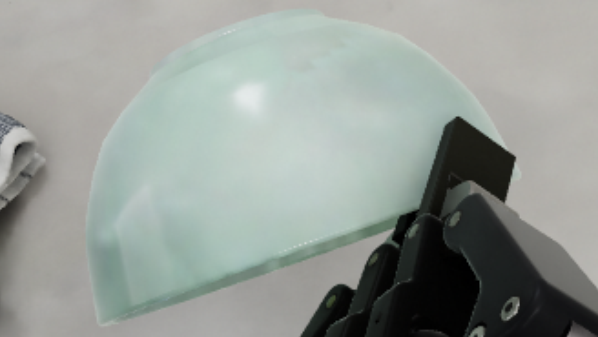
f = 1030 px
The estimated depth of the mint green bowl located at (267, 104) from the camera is 28.4 cm.
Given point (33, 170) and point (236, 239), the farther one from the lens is point (33, 170).
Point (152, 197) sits 28.7 cm from the camera.
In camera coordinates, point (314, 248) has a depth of 41.6 cm.
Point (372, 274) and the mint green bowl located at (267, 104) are 5.5 cm apart.
